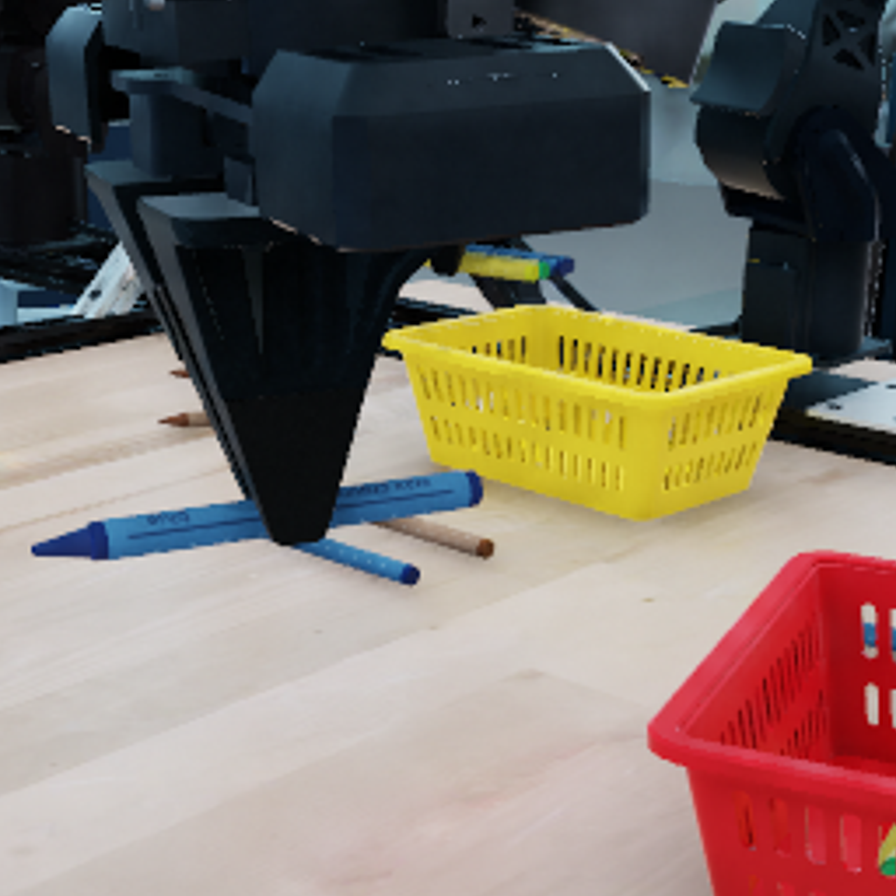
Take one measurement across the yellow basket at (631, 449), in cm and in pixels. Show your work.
Physical size: about 15.8 cm
Edge pixels: (406, 373), (762, 446)
Apparent size = sqrt((762 - 406)^2 + (446 - 373)^2) = 363 px
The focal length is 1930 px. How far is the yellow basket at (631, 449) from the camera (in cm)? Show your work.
Depth = focal length * physical size / apparent size = 1930 * 15.8 / 363 = 84.0 cm
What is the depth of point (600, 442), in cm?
78.7
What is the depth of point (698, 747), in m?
0.438
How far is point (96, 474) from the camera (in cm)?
84.8
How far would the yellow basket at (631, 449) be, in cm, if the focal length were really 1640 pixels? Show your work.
Depth = focal length * physical size / apparent size = 1640 * 15.8 / 363 = 71.4 cm
